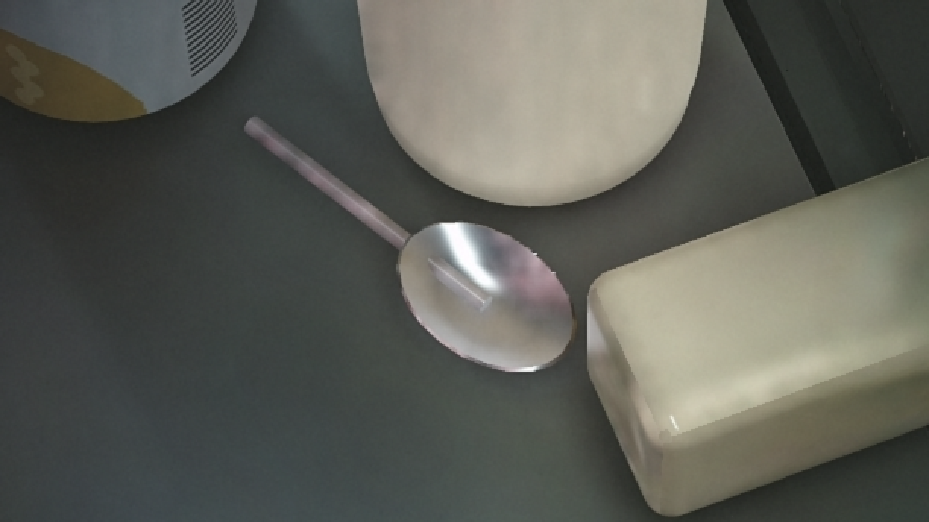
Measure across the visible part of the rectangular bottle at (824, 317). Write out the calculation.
True size: about 5.2 cm
Opposite edges: (784, 208), (871, 445)
Apparent size = sqrt((871 - 784)^2 + (445 - 208)^2) = 252 px
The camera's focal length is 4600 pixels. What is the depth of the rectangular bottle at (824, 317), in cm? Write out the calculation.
Depth = focal length * true size / apparent size = 4600 * 5.2 / 252 = 94.9 cm
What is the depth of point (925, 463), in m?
0.924
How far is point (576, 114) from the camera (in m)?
0.910
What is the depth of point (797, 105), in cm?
96.2
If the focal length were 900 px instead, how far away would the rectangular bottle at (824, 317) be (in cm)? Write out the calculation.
Depth = focal length * true size / apparent size = 900 * 5.2 / 252 = 18.6 cm
